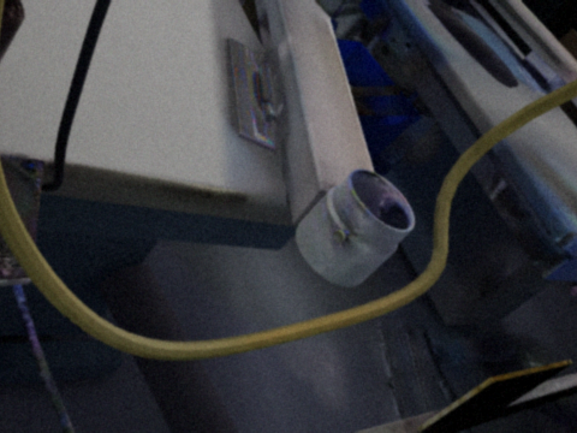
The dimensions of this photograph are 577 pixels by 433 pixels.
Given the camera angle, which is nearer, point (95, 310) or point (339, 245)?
point (339, 245)

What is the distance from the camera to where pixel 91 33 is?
50.1 centimetres

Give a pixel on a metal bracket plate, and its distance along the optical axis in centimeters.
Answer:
[256,104], 99.7 centimeters

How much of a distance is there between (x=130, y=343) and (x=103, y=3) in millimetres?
248

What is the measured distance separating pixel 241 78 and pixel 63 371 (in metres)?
0.718

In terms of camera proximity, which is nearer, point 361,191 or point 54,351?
point 361,191

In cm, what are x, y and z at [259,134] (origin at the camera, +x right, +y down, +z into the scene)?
(-4.2, -11.9, 94.2)

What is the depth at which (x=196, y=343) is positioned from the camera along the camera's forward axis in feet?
1.650

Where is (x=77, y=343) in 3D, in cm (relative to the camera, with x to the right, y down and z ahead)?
(-43.7, 26.3, 136.9)

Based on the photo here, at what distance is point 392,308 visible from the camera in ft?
1.865

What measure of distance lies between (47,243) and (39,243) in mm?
13

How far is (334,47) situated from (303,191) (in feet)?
1.409

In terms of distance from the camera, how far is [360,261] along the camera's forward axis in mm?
775

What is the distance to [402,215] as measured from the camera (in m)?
0.818

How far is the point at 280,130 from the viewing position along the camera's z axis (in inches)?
38.35

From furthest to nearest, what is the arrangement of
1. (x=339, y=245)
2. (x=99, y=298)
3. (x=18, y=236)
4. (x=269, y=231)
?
(x=99, y=298), (x=269, y=231), (x=339, y=245), (x=18, y=236)

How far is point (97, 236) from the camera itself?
1.140 m

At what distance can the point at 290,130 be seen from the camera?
94.5cm

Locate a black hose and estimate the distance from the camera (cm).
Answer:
[78, 78], 52.8 cm
